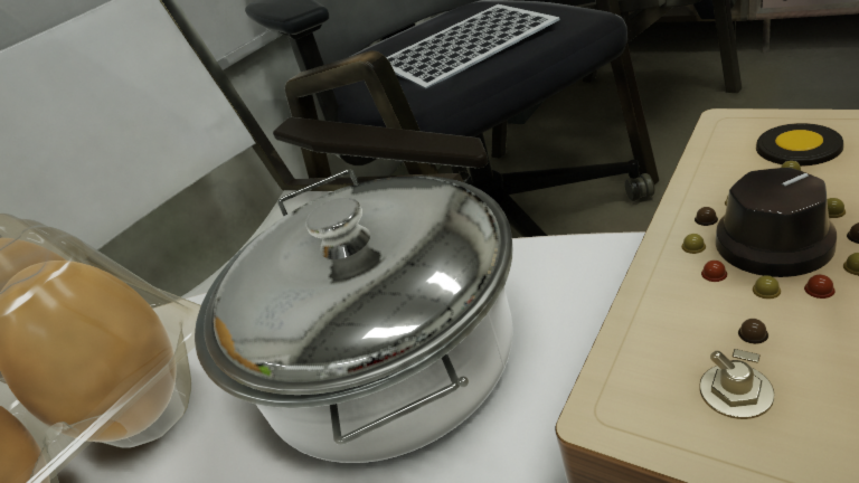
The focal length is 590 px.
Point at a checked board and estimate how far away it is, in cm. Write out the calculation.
Location: (485, 25)
Edges: (399, 75), (533, 12)
Apparent span = √((533 - 399)² + (75 - 12)²) = 148 px
Physical span ≈ 29.5 cm
Depth = focal length · physical span / apparent span = 590 · 29.5 / 148 = 117.6 cm
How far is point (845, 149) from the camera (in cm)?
17.7
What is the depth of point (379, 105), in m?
0.850
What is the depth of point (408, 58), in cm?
113.2
